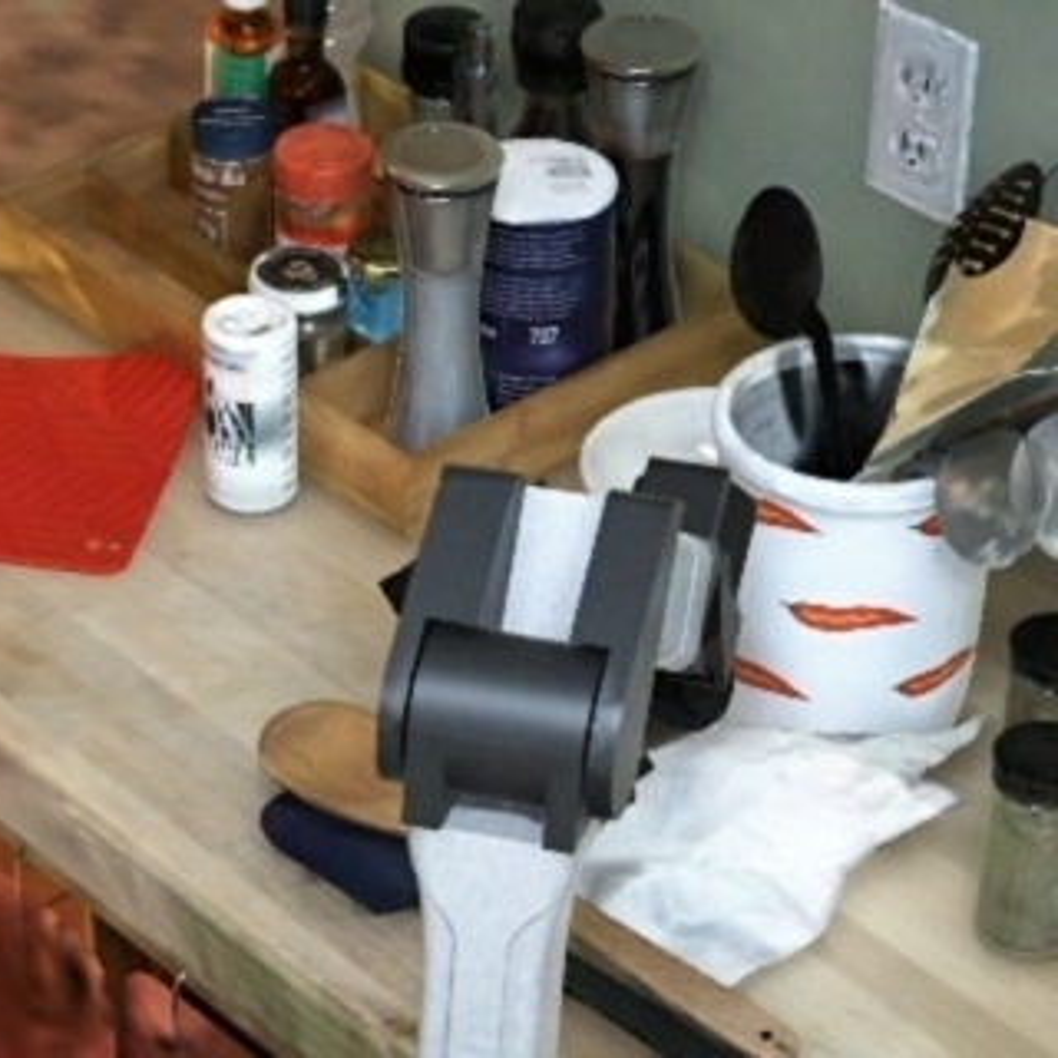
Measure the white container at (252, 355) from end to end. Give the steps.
Actual size ~ 11.8 cm
Edges: (249, 295), (249, 514)
Size in pixels = 514 - 295 = 219 px
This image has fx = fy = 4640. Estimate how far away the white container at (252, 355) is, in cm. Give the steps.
Distance = focal length * actual size / size in pixels = 4640 * 11.8 / 219 = 250.0 cm
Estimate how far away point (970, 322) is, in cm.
225.1
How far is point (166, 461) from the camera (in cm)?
250.8
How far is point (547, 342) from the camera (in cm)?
247.6
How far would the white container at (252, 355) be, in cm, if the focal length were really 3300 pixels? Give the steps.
Distance = focal length * actual size / size in pixels = 3300 * 11.8 / 219 = 177.8 cm
